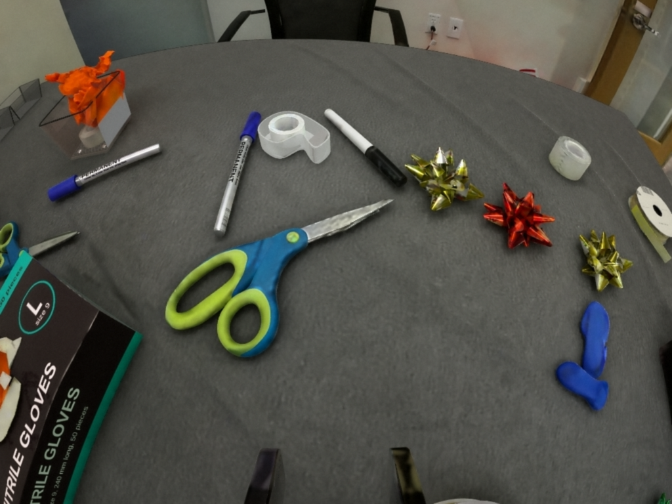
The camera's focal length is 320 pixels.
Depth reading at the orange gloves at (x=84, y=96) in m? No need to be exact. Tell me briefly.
Estimated at 0.25 m.
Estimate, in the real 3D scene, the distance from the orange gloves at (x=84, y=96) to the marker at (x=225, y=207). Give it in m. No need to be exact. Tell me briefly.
approx 0.23 m
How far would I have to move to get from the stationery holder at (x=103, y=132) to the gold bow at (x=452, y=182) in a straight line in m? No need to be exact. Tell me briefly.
About 0.41 m, straight-line.
